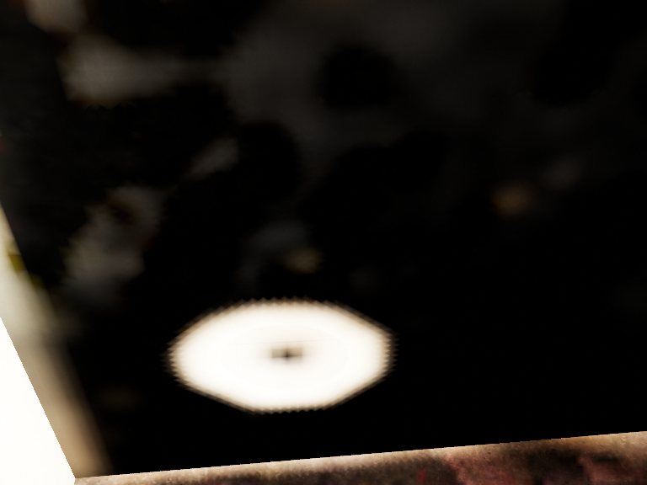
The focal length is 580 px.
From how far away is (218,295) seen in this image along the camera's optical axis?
4.771ft

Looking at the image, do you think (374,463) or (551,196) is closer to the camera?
(551,196)

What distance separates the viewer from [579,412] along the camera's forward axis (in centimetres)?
192.6

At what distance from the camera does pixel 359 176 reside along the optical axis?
4.201 ft

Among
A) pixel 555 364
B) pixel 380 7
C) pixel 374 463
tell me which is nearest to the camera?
pixel 380 7

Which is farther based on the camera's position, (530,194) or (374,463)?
(374,463)

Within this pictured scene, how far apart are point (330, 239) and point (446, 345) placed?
52.6 cm

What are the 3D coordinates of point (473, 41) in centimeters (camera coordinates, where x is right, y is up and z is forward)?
(28.8, 38.5, 111.9)

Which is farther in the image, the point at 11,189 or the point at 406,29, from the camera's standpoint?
the point at 11,189

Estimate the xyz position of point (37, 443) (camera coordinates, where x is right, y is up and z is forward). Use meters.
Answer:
(-0.782, -0.549, 1.596)

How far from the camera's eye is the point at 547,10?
1.10 meters

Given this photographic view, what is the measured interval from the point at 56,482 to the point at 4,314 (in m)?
0.60

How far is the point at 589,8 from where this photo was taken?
110.2 centimetres

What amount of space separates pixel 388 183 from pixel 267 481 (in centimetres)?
111.8

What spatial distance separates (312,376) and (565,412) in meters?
0.88

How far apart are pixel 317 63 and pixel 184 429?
1.20 metres

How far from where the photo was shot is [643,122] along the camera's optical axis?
1267 millimetres

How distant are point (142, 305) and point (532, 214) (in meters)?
0.98

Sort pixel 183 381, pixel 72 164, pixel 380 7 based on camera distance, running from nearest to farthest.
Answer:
1. pixel 380 7
2. pixel 72 164
3. pixel 183 381

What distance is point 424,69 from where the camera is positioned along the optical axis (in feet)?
3.75

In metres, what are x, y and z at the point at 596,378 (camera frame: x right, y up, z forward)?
(0.853, -0.424, 1.821)

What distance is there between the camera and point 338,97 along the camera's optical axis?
3.812 feet

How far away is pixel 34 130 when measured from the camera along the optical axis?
3.750 feet
